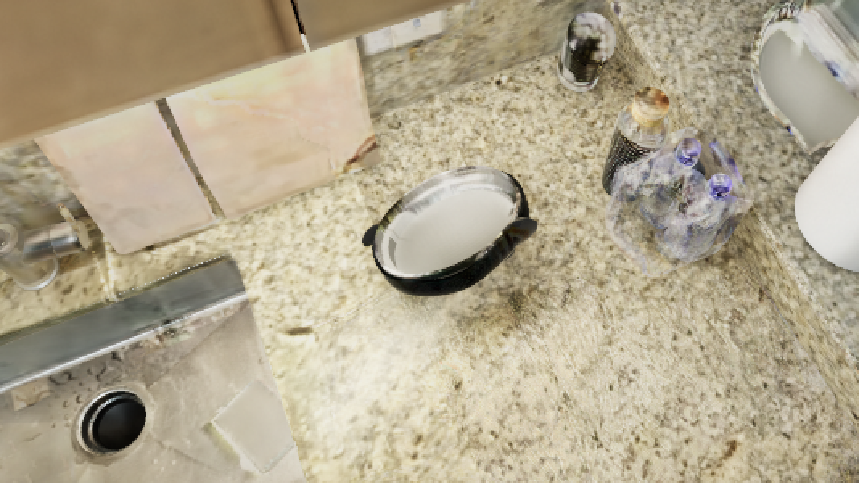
Query: How wide should I open the fingers to get around the black pan at x=467, y=208, in centimetres?
Result: 21.4 cm
Query: how far away is the small jar at x=575, y=55 from the black pan at x=467, y=208
Answer in centimetres.
Result: 28.0 cm
